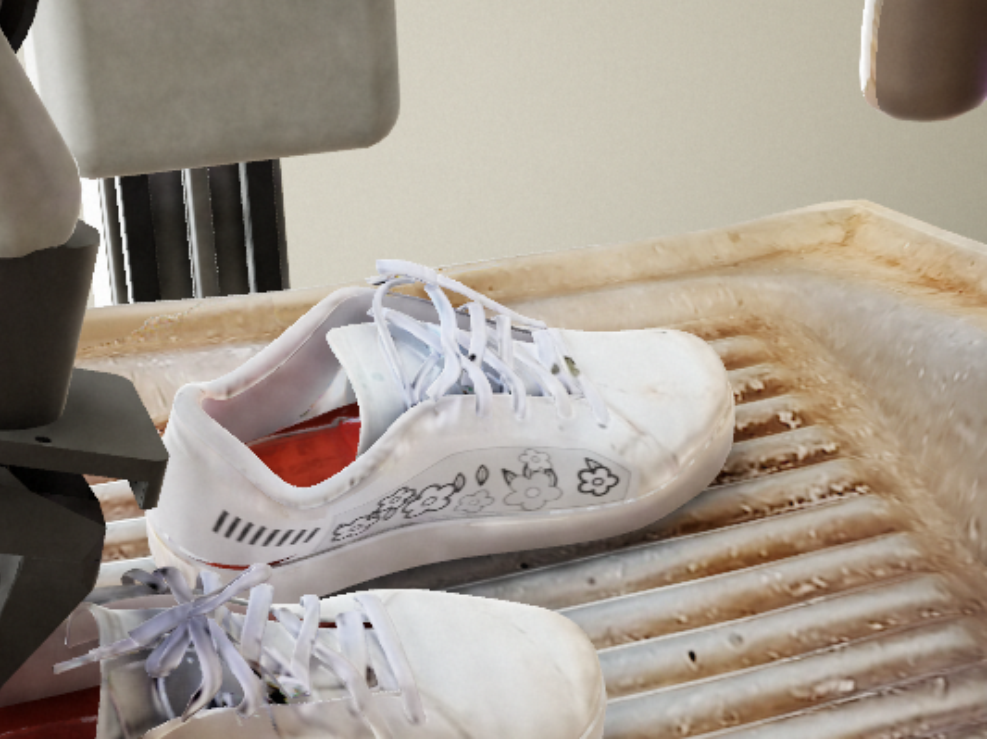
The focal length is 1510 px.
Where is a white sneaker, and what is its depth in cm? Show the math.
Location: (276, 458)
Endpoints: (396, 259), (459, 557)
Size in the image = sqrt((459 - 396)^2 + (557 - 259)^2) = 305 px
Physical size: about 10.4 cm
Distance = focal length * physical size / size in the image = 1510 * 10.4 / 305 = 51.5 cm
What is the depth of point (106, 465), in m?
0.36
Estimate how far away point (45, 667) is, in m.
0.44
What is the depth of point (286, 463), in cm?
52.6
